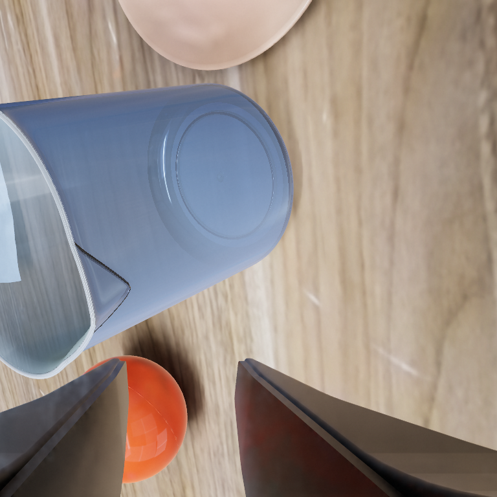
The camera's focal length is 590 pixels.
Looking down the gripper's axis, the fingertips are behind the translucent blue measuring cup by 5.4 cm.
With respect to the fingers, the point at [211, 321] is located on the right.
Measured along the approach axis, the fingertips are short of the point at [428, 397] by 4.6 cm.
From the end effector fingertips to the point at [477, 352] it is 10.6 cm.
The forward offset of the point at [211, 321] from the gripper's fingertips along the gripper's pointing direction is 10.5 cm.
The sideways correction needed to align the end effector with the translucent blue measuring cup is 0.5 cm to the left.
Centering the tool tip on the point at [428, 397] calls for a sideways translation of 7.9 cm to the right.
